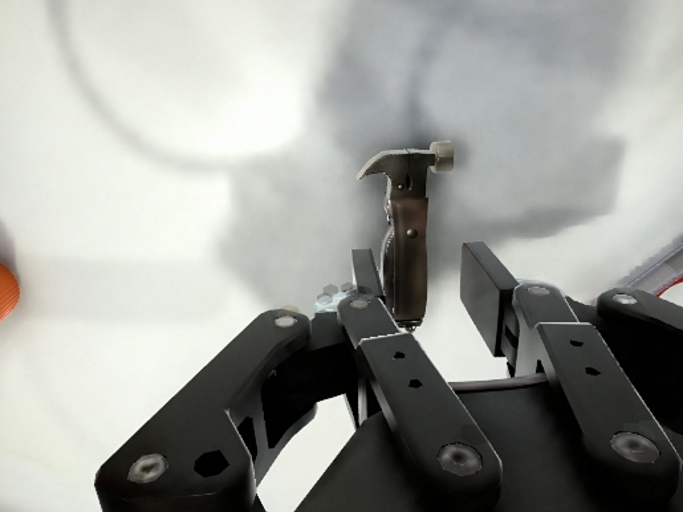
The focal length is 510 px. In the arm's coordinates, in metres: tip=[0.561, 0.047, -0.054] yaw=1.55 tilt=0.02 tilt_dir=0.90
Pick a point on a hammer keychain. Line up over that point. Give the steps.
Hammer keychain: at (409, 308)
Where the gripper would land: (410, 260)
Offset right in the image ≈ -0.001 m
Offset up in the image ≈ -0.019 m
Image right, in the arm's axes = (cos(yaw), sin(yaw)) = (cos(1.55), sin(1.55)) = (0.021, 1.000)
Image up, in the arm's axes = (-sin(yaw), cos(yaw)) = (-1.000, 0.021)
Move = offset right · image right + offset up · image up = -0.001 · (0.021, 1.000) + (-0.019) · (-1.000, 0.021) = (0.019, -0.001) m
Goal = tip + move = (0.561, 0.047) + (0.019, -0.001) = (0.580, 0.046) m
Length of the move = √(0.019² + (-0.001)²) = 0.019 m
Already lined up (within 0.02 m)? 0.019 < 0.02, so yes
